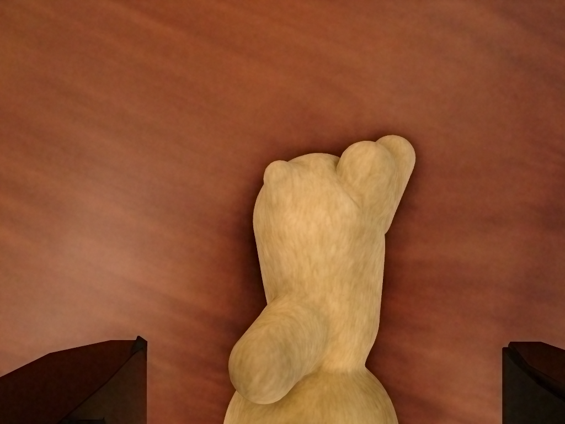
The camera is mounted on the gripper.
With respect to the TCP, which is closer, the yellow duck or the spot at 28,116? -> yellow duck
In image terms, is the spot at 438,45 left of the end effector? True or false? -> false
what's the forward distance to the spot at 191,189 from the fingertips along the gripper's pointing direction
I need it in m. Roughly is fine. -> 0.03
Is the spot at 191,189 positioned to the left or right of the gripper in this frame? -> left
Can you tell how far the spot at 438,45 is from the camera (m)? Roughly is fine. -> 0.09
